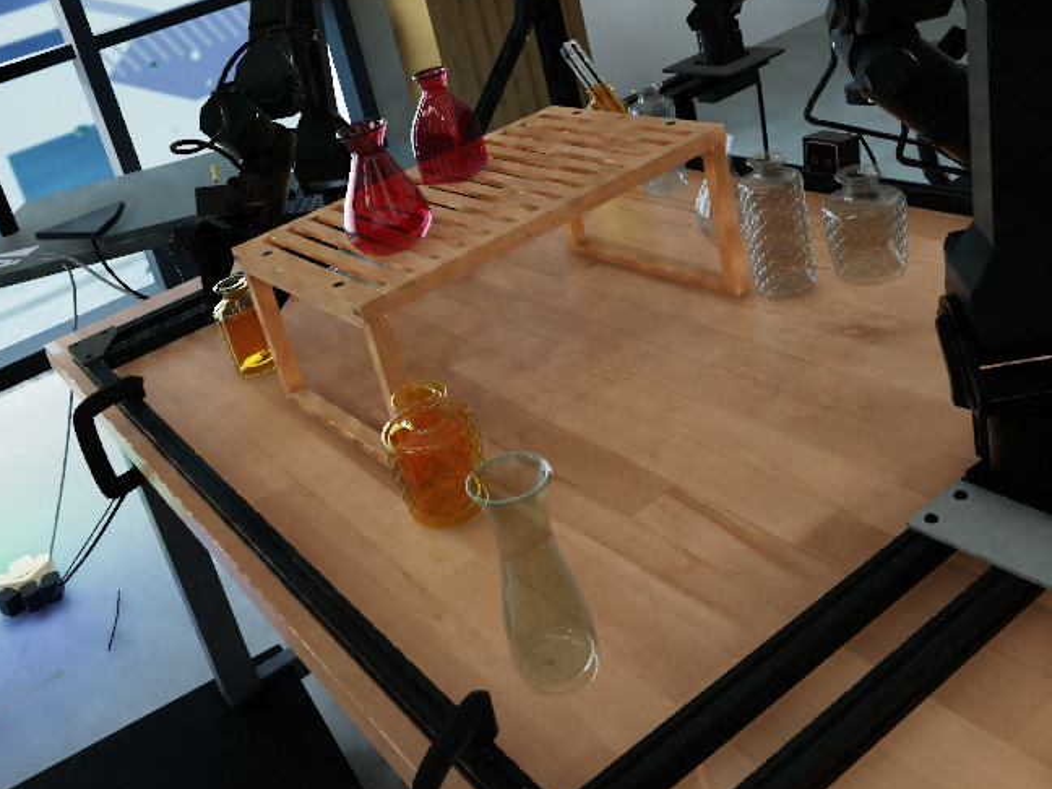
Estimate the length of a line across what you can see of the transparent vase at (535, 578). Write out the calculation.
Physical size ≈ 14.5 cm
Edges: (501, 454), (568, 696)
Size in pixels = √((568 − 501)² + (696 − 454)²) = 251 px
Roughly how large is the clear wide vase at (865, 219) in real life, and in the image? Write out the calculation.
Physical size ≈ 11.0 cm
Edges: (865, 164), (865, 285)
Size in pixels = 285 − 164 = 121 px
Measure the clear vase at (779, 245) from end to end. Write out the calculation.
Physical size ≈ 13.8 cm
Edges: (766, 151), (788, 299)
Size in pixels = √((788 − 766)² + (299 − 151)²) = 150 px
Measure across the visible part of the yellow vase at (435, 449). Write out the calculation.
Physical size ≈ 11.1 cm
Edges: (413, 383), (460, 525)
Size in pixels = √((460 − 413)² + (525 − 383)²) = 150 px
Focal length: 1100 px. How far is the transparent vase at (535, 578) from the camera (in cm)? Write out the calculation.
Distance = focal length × physical size / size in pixels = 1100 × 14.5 / 251 = 63.5 cm
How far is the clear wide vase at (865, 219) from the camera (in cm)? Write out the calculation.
Distance = focal length × physical size / size in pixels = 1100 × 11.0 / 121 = 100.0 cm
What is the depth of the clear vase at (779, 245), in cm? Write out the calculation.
Distance = focal length × physical size / size in pixels = 1100 × 13.8 / 150 = 101.2 cm
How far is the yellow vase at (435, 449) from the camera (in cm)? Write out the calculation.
Distance = focal length × physical size / size in pixels = 1100 × 11.1 / 150 = 81.4 cm
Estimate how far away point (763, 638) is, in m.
0.649
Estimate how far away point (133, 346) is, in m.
1.284
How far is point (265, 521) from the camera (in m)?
0.863
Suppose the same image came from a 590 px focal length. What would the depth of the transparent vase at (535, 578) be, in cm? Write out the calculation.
Distance = focal length × physical size / size in pixels = 590 × 14.5 / 251 = 34.1 cm
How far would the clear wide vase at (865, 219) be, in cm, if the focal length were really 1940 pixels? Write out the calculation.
Distance = focal length × physical size / size in pixels = 1940 × 11.0 / 121 = 176.4 cm
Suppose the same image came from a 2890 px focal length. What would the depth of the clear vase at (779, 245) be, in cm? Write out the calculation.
Distance = focal length × physical size / size in pixels = 2890 × 13.8 / 150 = 265.9 cm
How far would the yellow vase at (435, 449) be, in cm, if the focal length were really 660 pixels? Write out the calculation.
Distance = focal length × physical size / size in pixels = 660 × 11.1 / 150 = 48.8 cm
